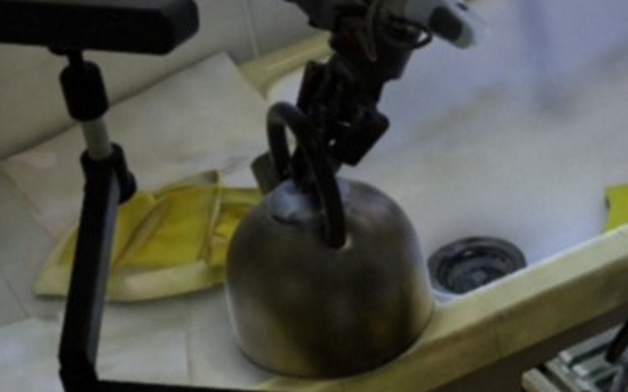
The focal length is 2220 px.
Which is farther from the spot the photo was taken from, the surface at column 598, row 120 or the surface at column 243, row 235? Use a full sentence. Of the surface at column 598, row 120 and the surface at column 243, row 235, the one sitting further away is the surface at column 598, row 120.
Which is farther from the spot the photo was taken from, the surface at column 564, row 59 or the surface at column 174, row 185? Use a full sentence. Of the surface at column 564, row 59 and the surface at column 174, row 185, the one sitting further away is the surface at column 564, row 59.
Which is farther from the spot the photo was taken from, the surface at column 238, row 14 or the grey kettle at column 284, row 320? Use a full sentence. Of the surface at column 238, row 14 and the grey kettle at column 284, row 320, the one sitting further away is the surface at column 238, row 14.
